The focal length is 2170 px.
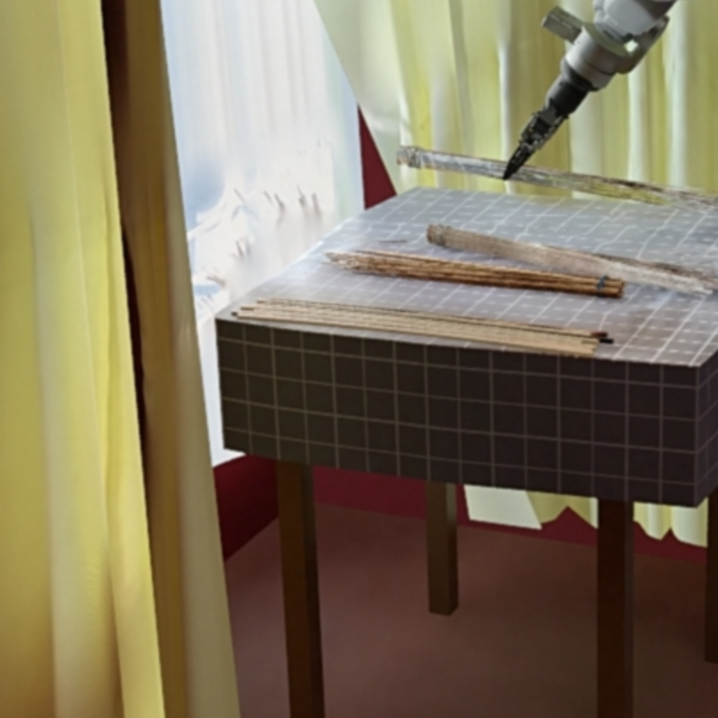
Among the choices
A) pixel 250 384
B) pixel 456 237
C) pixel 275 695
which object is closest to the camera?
pixel 250 384

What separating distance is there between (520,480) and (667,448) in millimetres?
211

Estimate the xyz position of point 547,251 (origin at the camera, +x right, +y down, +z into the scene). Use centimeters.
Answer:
(27.9, -15.8, 321.0)

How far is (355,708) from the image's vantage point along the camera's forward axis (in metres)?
3.507

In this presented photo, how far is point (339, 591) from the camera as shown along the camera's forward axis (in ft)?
12.829

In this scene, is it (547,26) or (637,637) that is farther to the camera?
(637,637)

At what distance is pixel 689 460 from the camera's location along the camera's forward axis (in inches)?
111.80

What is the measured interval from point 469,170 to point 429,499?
75.8 centimetres

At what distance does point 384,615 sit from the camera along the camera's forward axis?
150.24 inches

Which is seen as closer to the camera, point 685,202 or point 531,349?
point 531,349

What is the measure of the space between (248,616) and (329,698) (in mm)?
339

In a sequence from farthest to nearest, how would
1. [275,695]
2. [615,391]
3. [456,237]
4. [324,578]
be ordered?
[324,578], [275,695], [456,237], [615,391]

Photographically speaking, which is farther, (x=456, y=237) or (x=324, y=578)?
(x=324, y=578)

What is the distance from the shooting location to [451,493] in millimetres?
3744

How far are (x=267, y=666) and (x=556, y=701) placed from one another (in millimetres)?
498

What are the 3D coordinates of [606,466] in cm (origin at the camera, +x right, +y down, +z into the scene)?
(32.8, 14.2, 288.2)

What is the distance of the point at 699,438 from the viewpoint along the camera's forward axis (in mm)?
2832

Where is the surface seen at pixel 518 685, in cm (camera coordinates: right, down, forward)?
(26.2, 53.5, 355.9)

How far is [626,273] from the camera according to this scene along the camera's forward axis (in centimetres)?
311.9

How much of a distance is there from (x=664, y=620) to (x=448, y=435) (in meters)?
0.971

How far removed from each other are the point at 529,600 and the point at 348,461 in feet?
3.046

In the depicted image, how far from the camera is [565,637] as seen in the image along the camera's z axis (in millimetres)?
3713

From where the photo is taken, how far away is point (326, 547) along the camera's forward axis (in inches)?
160.94
